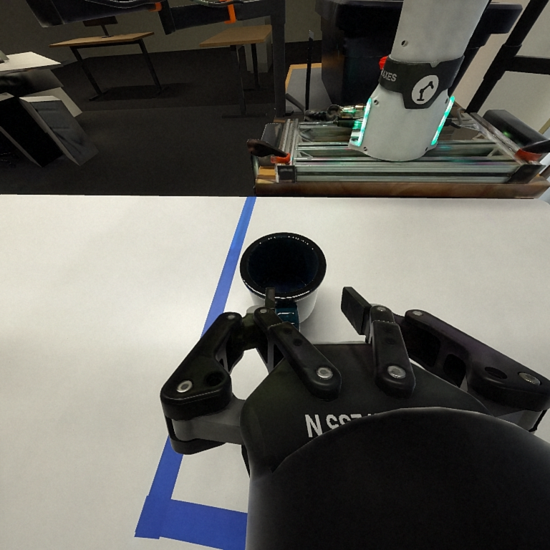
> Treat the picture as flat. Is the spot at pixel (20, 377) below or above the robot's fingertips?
below
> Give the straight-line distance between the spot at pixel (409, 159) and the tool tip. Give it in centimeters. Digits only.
42.9
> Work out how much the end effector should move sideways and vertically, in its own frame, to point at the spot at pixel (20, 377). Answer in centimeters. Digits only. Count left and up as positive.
[37.1, -14.7]
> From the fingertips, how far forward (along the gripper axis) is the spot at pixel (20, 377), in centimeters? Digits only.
6.5
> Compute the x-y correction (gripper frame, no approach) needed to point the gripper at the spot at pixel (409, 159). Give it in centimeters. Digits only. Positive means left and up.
[-25.5, 16.2]
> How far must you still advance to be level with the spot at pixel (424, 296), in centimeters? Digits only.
11.7
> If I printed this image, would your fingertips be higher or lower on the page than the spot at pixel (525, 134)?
lower
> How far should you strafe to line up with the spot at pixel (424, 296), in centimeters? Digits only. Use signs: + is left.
-20.2
